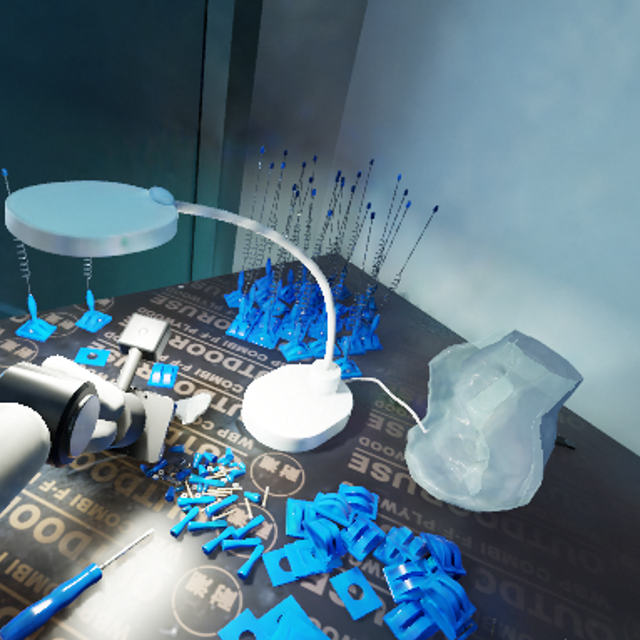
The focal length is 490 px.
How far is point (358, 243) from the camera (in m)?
1.044
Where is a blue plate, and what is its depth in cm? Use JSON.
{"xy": [226, 635], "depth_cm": 42.1}
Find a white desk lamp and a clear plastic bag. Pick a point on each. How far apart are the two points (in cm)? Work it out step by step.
White desk lamp: pixel (112, 224), depth ≈ 36.5 cm
Clear plastic bag: pixel (473, 455), depth ≈ 59.9 cm
Difference across the image ≈ 43.3 cm
Depth difference = 59.9 - 36.5 = 23.4 cm
Distance = sqrt(difference across the image^2 + depth difference^2) = sqrt(43.3^2 + 23.4^2) = 49.2 cm
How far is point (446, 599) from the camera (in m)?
0.442
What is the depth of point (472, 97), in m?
0.767
